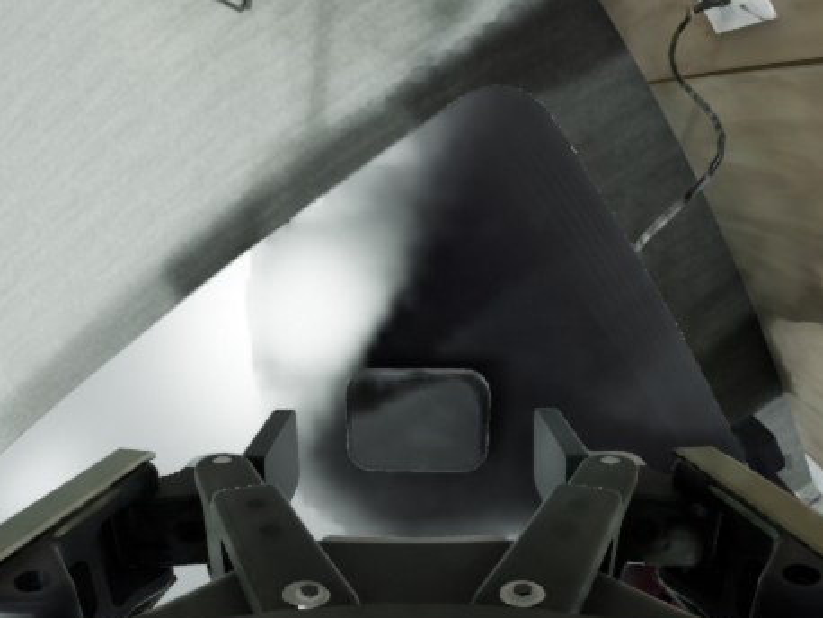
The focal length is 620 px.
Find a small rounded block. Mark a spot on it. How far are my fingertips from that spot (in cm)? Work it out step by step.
Where the fingertips would meet: at (416, 444), depth: about 16.9 cm
Small rounded block: at (383, 414), depth: about 17.6 cm
Forward = object depth - fingertip depth = 17.6 - 16.9 = 0.7 cm
Right of the fingertips: about -1.0 cm
Down from the fingertips: about -0.7 cm
Distance = sqrt(forward^2 + right^2 + down^2) = sqrt(0.7^2 + (-1.0)^2 + (-0.7)^2) = 1.4 cm
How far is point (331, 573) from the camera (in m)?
0.072
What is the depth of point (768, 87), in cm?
64.9
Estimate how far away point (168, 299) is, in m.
1.165
